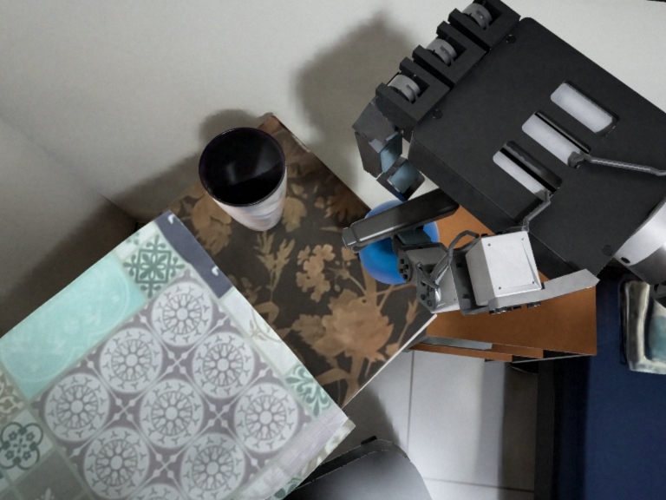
the folded cream cloth @ [642, 287] z-depth = 96.1 cm
distance from camera to the white cup @ [244, 176] = 58.6 cm
line length the spot at pixel [252, 184] to the white cup @ [244, 176] = 2.0 cm
the spot at pixel [16, 2] camera distance = 56.5 cm
